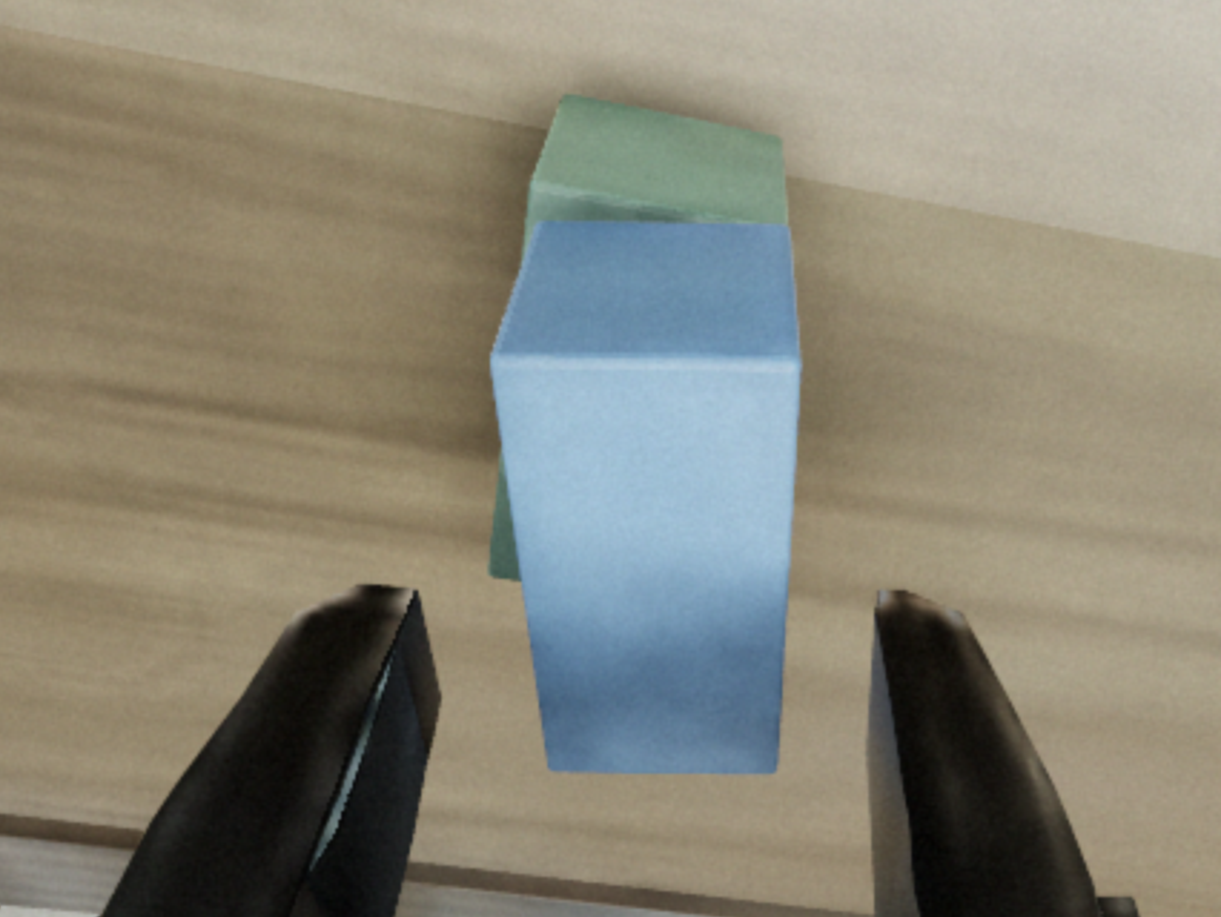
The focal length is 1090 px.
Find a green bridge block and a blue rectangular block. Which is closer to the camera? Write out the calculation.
Green bridge block: pixel (720, 173), depth ≈ 13.0 cm
Blue rectangular block: pixel (611, 402), depth ≈ 10.1 cm
Compare the depths: 10.1 < 13.0
Closer to the camera: blue rectangular block
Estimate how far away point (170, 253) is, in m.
0.155
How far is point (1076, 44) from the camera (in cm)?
13.7
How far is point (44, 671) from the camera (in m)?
0.207
